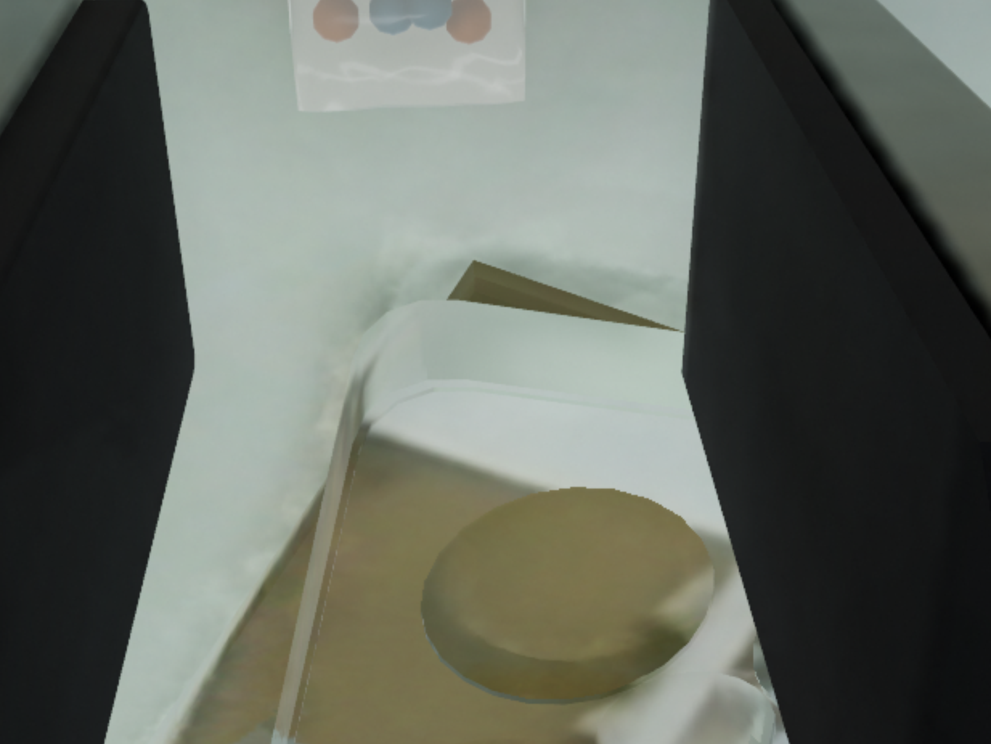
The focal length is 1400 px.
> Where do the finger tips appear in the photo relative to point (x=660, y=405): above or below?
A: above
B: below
A
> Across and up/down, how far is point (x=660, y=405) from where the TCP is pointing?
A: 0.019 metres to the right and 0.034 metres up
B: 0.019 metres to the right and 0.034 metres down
B
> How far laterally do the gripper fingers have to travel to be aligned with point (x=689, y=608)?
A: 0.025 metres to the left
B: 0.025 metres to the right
B
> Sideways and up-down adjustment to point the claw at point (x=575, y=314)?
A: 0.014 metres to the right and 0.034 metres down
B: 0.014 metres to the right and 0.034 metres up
A
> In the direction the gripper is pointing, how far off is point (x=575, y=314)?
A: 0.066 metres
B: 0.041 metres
B
